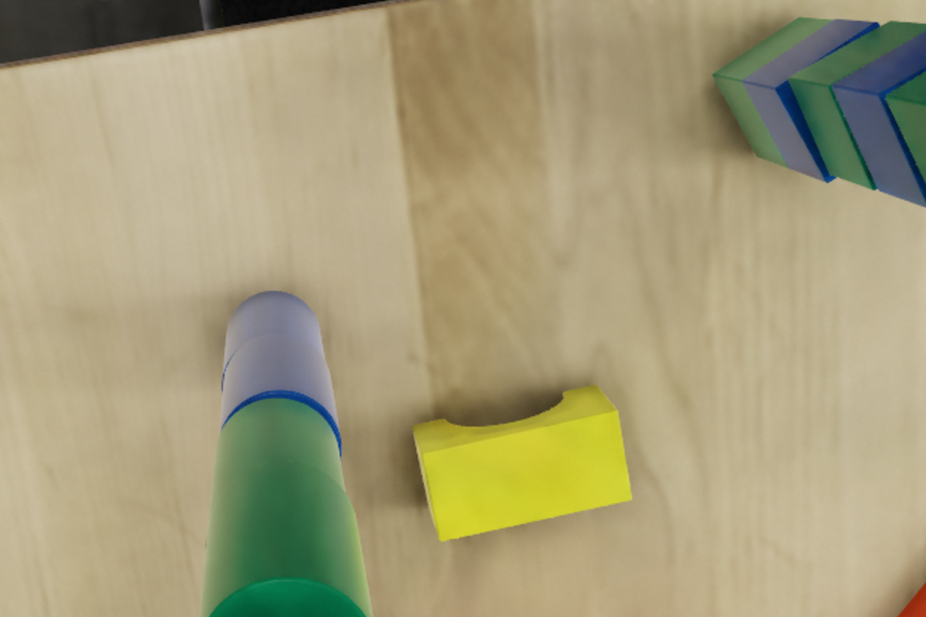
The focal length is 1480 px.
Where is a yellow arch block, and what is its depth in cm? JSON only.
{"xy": [494, 493], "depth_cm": 44.8}
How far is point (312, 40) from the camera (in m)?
0.434
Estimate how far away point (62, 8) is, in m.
1.267
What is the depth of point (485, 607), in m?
0.494
